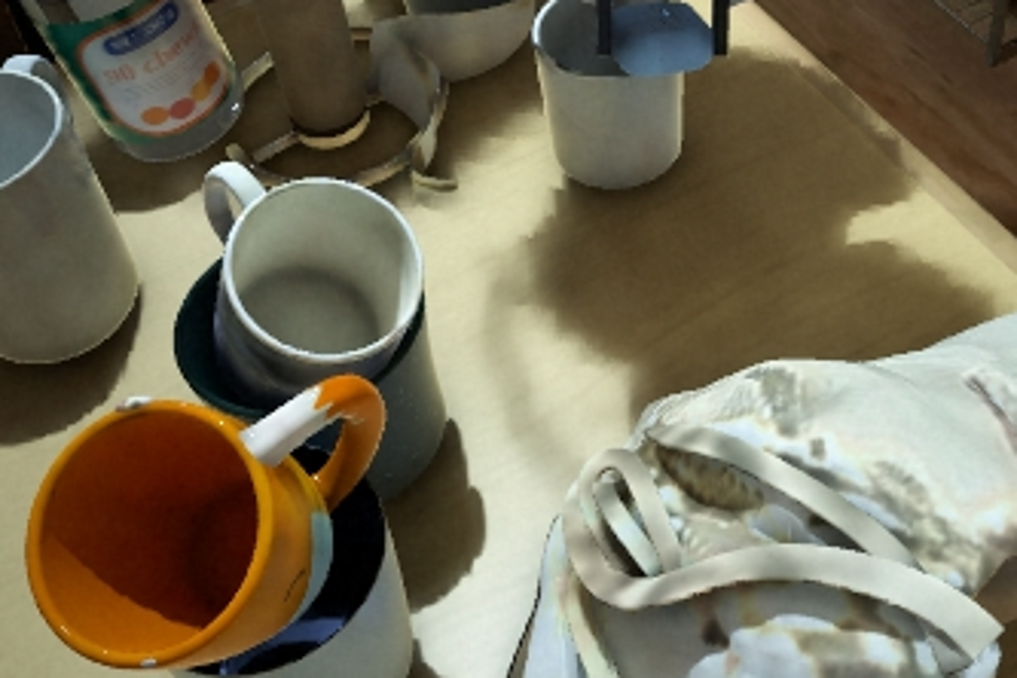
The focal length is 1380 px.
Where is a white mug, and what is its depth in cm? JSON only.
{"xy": [343, 258], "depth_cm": 60.9}
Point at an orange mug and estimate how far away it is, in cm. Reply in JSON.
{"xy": [212, 539], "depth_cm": 52.7}
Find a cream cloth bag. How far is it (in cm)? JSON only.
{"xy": [691, 667], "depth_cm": 48.2}
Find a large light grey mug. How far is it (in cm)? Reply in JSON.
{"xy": [53, 242], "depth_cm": 63.0}
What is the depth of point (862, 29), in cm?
200.6
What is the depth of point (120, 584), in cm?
48.7
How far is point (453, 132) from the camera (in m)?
0.781
